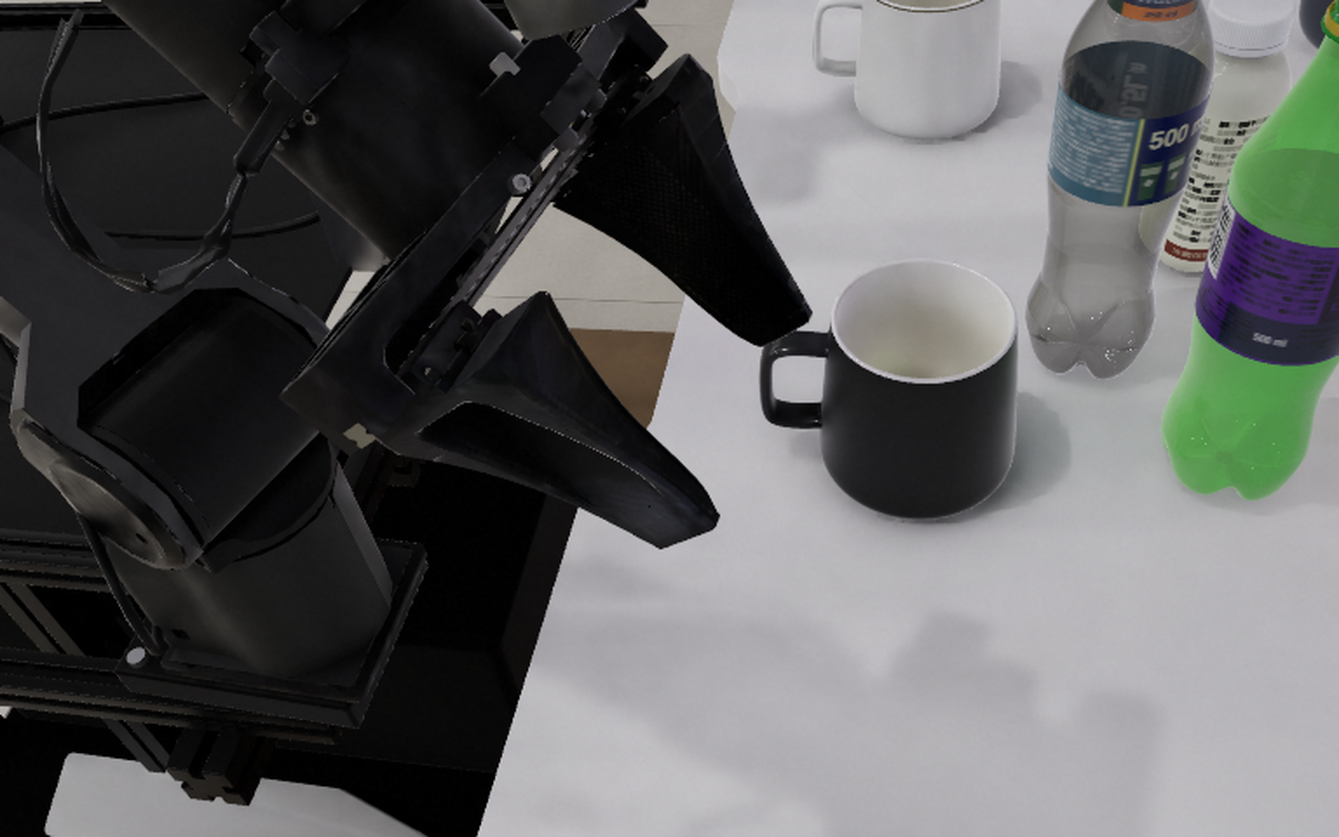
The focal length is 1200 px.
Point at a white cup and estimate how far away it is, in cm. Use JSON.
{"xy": [907, 63], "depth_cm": 74.2}
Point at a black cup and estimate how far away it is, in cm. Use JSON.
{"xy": [900, 447], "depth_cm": 53.4}
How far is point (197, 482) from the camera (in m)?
0.405
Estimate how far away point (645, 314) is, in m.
1.750
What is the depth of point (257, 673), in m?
0.504
